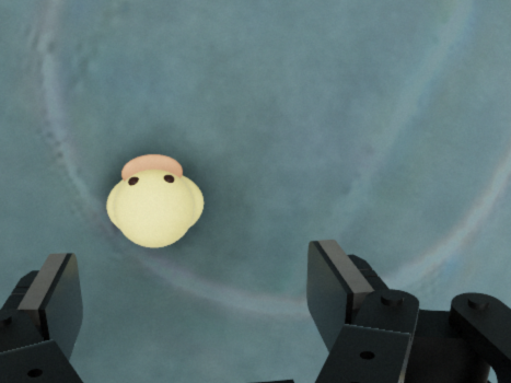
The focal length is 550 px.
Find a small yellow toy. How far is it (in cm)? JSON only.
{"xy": [143, 190], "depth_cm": 19.0}
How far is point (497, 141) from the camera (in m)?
0.220
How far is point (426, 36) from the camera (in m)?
0.208
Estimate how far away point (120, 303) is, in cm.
23.5
